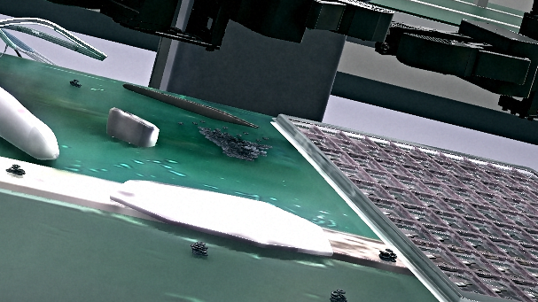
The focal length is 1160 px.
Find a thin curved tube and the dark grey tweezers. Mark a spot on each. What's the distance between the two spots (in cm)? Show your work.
Thin curved tube: pixel (8, 24), depth ≈ 97.2 cm
Dark grey tweezers: pixel (205, 112), depth ≈ 108.1 cm
Difference across the image ≈ 18.1 cm
Depth difference = 108.1 - 97.2 = 10.9 cm
Total distance = √(difference across the image² + depth difference²) = √(18.1² + 10.9²) = 21.1 cm
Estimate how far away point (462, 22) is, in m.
1.12
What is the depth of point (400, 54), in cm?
103.4
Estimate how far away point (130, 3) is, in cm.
89.9
